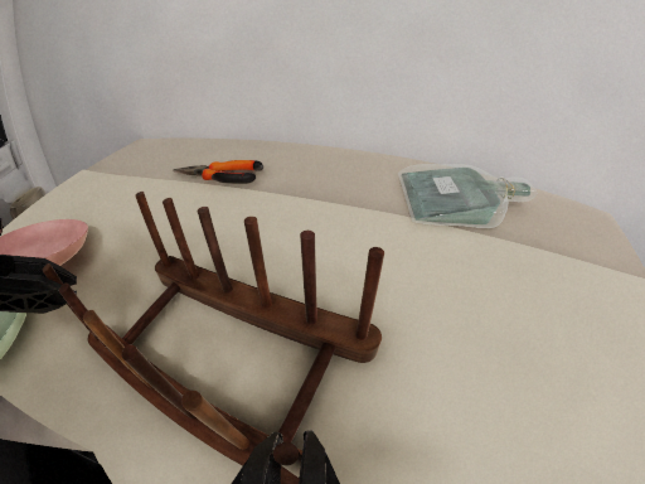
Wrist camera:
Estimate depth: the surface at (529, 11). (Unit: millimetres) 258 mm.
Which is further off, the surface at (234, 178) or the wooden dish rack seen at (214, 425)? The surface at (234, 178).
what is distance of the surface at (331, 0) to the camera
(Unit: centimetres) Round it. 36 cm.
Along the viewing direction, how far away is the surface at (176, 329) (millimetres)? 210 mm.
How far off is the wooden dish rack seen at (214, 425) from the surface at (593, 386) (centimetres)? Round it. 29 cm.
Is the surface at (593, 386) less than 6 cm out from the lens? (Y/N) N.
